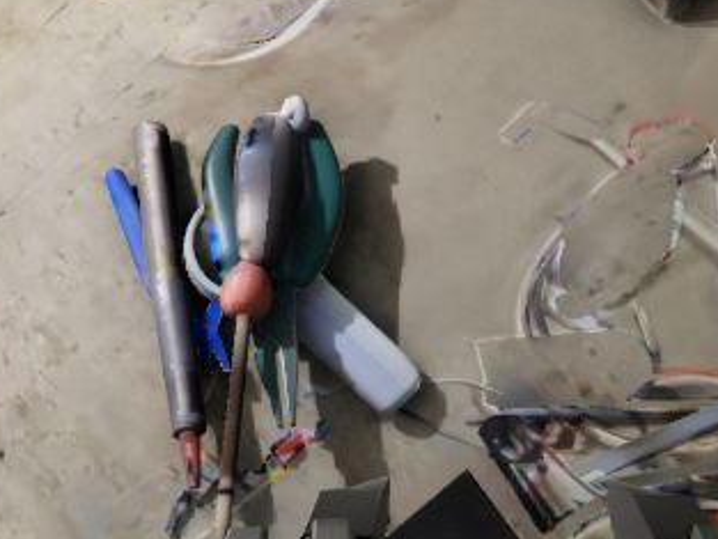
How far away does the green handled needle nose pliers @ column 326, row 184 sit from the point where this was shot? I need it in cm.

47.5 cm

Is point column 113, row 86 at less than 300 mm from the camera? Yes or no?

No

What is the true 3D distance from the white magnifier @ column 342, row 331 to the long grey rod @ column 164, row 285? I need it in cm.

8.6 cm

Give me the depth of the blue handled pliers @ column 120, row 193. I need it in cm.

50.2 cm

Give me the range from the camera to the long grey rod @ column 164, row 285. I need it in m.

0.466 m

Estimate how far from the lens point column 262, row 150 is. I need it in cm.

46.1 cm

